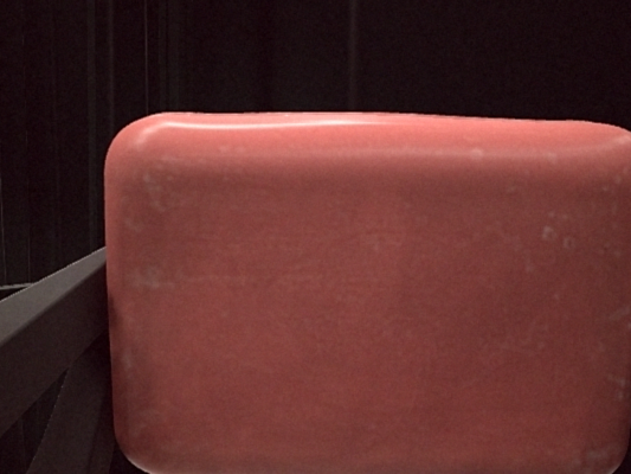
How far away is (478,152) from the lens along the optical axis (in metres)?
0.102

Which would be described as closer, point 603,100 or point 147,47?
point 603,100

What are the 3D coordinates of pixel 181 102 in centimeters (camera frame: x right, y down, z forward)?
(-26.0, -26.1, 150.0)

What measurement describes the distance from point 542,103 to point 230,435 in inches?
56.85

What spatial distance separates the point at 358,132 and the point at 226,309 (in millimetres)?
30

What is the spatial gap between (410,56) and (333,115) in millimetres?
1537

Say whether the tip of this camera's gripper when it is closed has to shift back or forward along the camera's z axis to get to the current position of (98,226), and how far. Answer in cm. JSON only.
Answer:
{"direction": "forward", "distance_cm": 138.9}

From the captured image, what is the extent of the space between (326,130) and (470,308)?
3.1cm

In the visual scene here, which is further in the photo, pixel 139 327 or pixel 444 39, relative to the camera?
pixel 444 39

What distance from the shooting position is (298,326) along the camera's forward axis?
0.105 metres

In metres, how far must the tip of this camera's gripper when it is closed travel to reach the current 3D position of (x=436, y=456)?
0.033

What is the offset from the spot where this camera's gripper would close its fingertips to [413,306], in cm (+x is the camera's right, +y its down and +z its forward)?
(0.5, 0.3, -2.5)

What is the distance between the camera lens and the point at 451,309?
0.105m

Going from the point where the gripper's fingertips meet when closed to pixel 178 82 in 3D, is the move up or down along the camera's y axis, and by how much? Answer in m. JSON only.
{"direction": "up", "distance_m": 0.305}

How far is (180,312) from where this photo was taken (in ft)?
0.344

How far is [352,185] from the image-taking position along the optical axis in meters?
0.101

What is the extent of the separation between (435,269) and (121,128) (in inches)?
62.19

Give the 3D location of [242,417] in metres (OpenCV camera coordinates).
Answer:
(-0.010, 0.025, 0.109)

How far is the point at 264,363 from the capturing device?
107mm

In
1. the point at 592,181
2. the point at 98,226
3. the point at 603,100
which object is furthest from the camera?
the point at 98,226

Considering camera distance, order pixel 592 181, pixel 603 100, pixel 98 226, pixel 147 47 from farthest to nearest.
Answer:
pixel 147 47, pixel 98 226, pixel 603 100, pixel 592 181

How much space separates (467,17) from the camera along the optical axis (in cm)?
154.4

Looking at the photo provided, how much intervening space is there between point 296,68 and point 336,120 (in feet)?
5.494

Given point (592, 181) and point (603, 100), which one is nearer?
point (592, 181)

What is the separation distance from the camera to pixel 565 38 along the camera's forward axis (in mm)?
1433

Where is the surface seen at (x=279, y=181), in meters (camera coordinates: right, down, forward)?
(-0.005, -0.007, 0.101)

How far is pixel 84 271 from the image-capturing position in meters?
0.107
